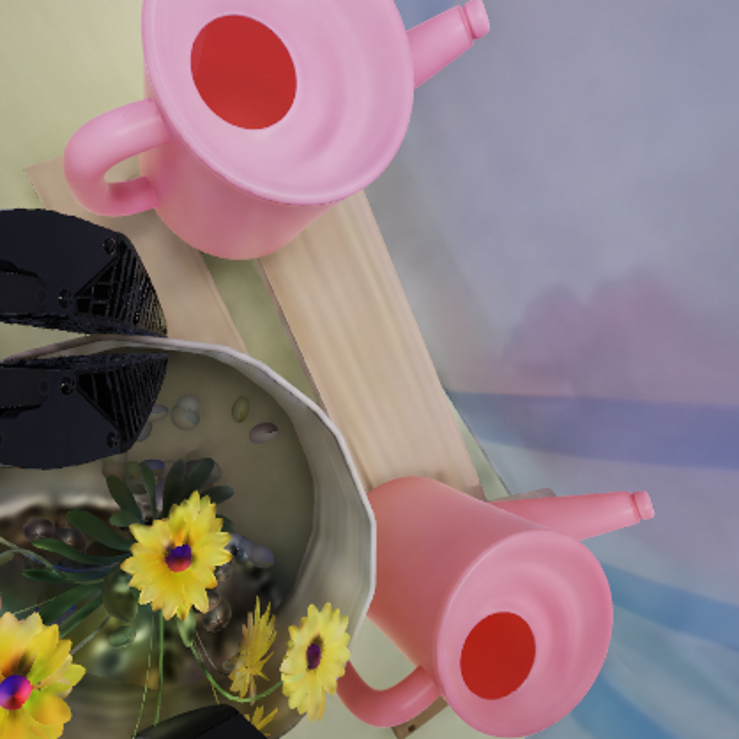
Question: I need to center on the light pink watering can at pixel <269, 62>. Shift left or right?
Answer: Right.

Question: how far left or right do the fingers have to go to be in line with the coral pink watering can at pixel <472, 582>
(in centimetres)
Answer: Right: 12.2 centimetres.

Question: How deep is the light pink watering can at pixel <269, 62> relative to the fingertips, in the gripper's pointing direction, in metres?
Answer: 0.080 metres.

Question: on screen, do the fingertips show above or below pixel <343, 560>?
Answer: Above.

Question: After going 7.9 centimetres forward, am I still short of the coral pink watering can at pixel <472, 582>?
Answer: No.

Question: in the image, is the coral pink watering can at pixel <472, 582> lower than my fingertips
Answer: Yes.

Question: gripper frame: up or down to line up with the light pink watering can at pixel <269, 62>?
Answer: Up.

